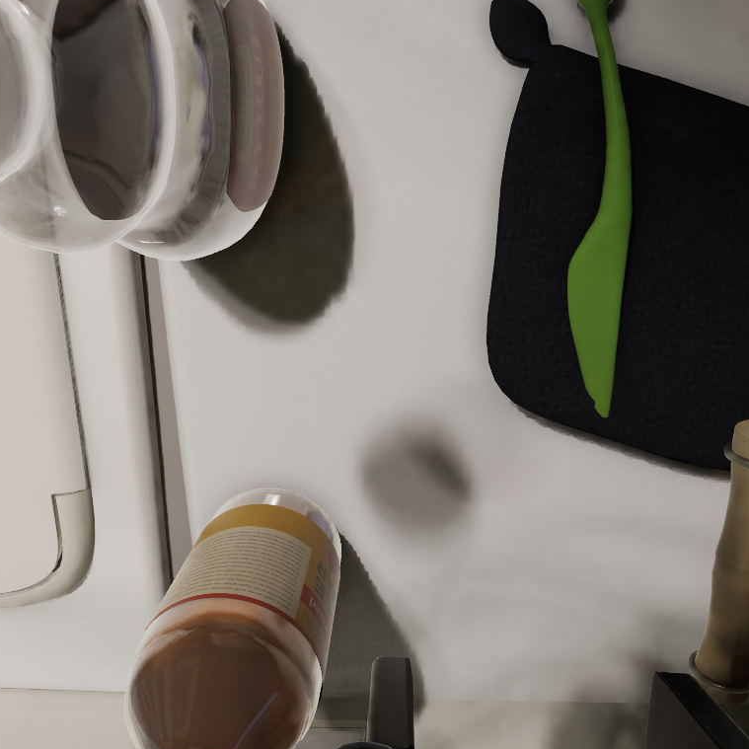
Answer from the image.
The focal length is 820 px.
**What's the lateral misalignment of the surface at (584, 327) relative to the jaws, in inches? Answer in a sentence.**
The left-right offset of the surface at (584, 327) with respect to the end effector is 2.0 inches to the right.

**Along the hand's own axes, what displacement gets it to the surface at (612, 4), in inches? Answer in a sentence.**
Measured from the fingertips in the gripper's frame, the surface at (612, 4) lies 2.1 inches to the right, 7.4 inches up and 6.8 inches forward.

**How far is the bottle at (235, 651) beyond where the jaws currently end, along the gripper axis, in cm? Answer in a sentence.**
Depth-wise, along the approach, the bottle at (235, 651) lies in front of the fingers by 9.1 centimetres.

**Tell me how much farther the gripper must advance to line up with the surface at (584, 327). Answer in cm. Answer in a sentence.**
Only counting the approach direction, the surface at (584, 327) is forward of the fingertip plane by 17.8 centimetres.

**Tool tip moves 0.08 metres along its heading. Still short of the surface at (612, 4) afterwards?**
Yes

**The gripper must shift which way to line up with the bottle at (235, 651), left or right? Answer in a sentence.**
Relative to the end effector, the bottle at (235, 651) falls on the left.

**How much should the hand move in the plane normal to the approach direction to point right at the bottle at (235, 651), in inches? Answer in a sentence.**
Aligning the claw with the bottle at (235, 651) in the tool frame takes 3.0 inches to the left and 1.1 inches down.

